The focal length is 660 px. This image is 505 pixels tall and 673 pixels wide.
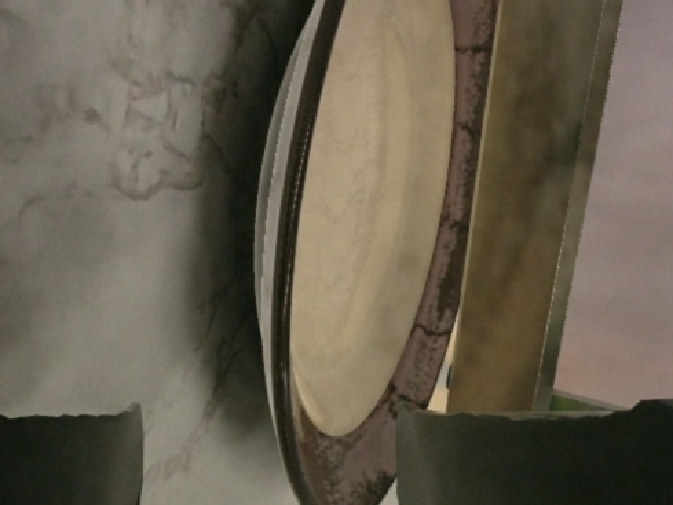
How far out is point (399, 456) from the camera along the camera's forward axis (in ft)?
0.360

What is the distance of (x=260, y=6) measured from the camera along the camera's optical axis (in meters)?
0.171

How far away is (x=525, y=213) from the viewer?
232 millimetres

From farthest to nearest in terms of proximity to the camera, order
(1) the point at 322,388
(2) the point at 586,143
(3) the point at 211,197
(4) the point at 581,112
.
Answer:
(2) the point at 586,143 > (1) the point at 322,388 > (4) the point at 581,112 > (3) the point at 211,197

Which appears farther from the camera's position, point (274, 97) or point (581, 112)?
point (581, 112)

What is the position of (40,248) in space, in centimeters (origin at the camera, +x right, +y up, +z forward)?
(-5.3, 0.1, 11.3)

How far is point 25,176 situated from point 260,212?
70 millimetres

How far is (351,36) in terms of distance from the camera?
21.1 centimetres

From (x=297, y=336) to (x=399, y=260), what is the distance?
0.105m

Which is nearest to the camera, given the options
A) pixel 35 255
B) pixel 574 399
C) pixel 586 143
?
pixel 35 255

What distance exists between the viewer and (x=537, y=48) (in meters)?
0.216

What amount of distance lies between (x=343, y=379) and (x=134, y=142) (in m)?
0.151

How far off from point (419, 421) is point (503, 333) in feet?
0.522

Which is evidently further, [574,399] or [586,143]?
[574,399]

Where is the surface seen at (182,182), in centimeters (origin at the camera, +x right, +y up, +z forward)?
(-3.6, 1.6, 15.1)

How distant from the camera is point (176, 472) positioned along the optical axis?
0.173m

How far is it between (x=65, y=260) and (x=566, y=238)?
0.442 metres

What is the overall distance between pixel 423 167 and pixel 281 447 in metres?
0.185

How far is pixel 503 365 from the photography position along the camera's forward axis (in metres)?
0.250

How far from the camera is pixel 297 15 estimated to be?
0.191 meters

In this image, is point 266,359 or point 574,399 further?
point 574,399

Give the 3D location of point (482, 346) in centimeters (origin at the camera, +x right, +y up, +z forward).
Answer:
(5.3, -3.4, 25.1)

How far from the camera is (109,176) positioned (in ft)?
0.417
